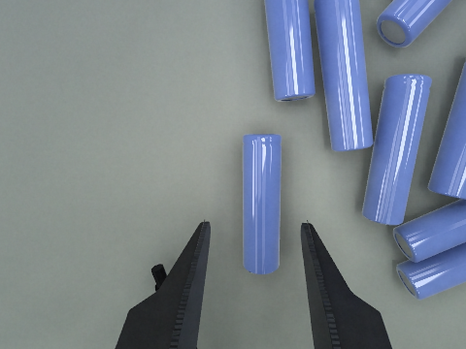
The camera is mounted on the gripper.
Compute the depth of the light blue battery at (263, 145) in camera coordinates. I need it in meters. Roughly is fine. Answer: It's about 0.11 metres away.
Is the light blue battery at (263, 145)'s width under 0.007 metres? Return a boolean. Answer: False
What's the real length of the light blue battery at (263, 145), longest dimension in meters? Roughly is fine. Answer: My estimate is 0.06 metres.
